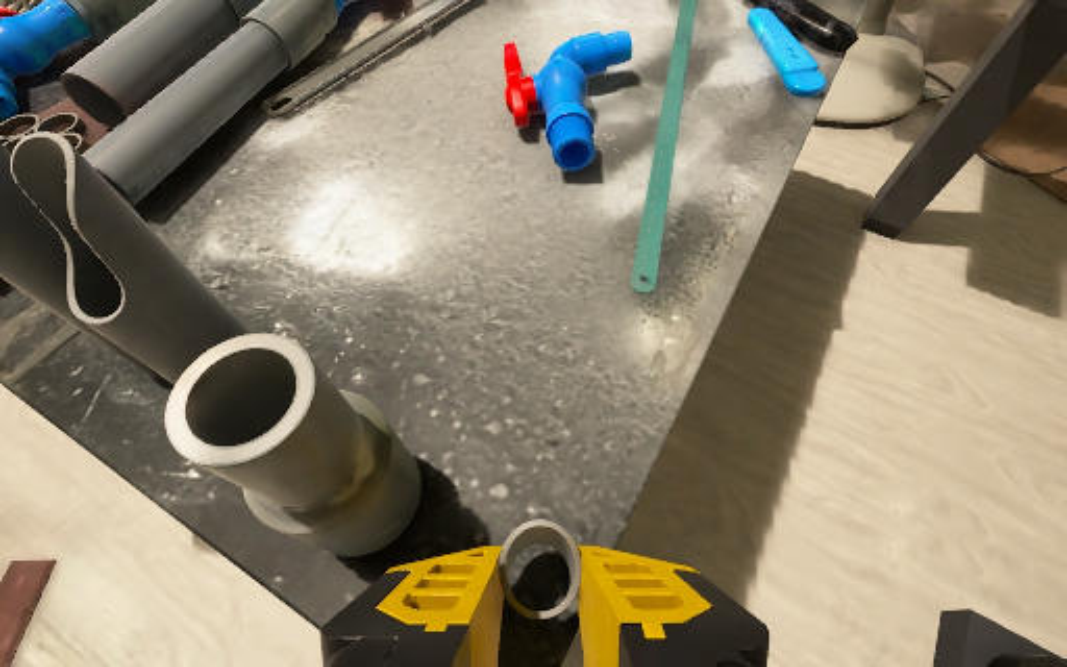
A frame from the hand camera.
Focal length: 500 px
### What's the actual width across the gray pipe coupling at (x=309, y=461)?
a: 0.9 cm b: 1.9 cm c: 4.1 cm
c

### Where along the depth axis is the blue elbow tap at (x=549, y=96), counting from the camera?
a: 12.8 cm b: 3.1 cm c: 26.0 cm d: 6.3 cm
c

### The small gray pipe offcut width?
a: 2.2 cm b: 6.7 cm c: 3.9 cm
a

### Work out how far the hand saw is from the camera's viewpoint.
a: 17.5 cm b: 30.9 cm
b

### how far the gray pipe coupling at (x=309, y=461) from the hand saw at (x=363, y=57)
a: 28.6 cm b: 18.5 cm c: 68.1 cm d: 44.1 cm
a

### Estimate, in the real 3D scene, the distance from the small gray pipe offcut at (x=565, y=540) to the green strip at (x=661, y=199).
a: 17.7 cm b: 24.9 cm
a

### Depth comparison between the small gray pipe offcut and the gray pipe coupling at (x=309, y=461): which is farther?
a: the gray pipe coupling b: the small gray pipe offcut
b

